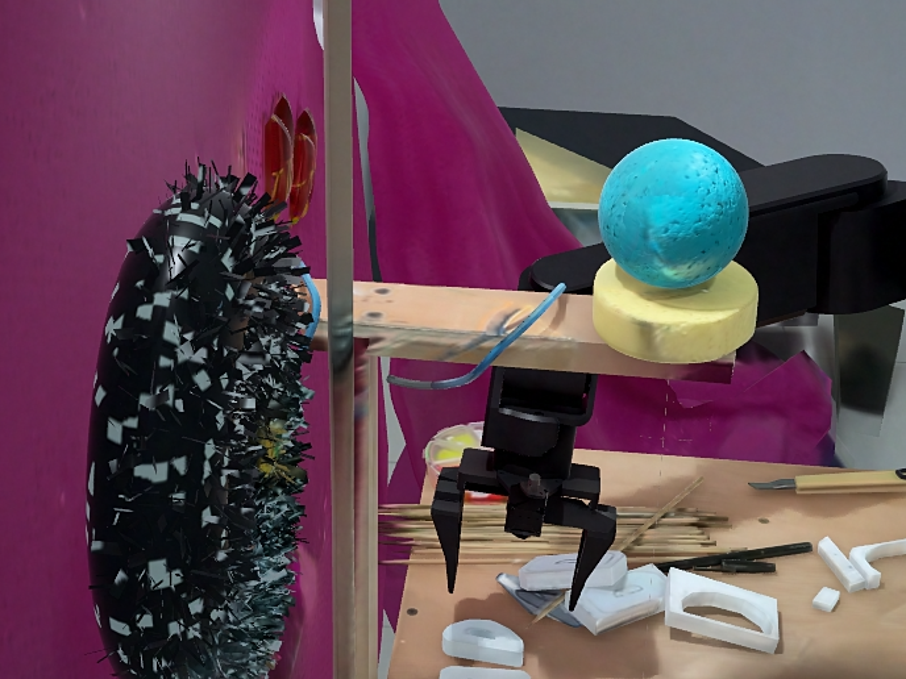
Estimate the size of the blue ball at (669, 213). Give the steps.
True span ≈ 8.8 cm
Endpoints: (597, 213), (747, 213)
Apparent span = 747 − 597 = 150 px
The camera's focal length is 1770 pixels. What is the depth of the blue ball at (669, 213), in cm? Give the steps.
Depth = focal length × true span / apparent span = 1770 × 8.8 / 150 = 103.8 cm
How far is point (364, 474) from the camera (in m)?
1.13
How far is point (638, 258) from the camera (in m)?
1.04
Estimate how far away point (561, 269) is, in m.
1.28
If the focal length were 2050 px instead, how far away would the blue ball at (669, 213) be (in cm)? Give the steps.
Depth = focal length × true span / apparent span = 2050 × 8.8 / 150 = 120.3 cm
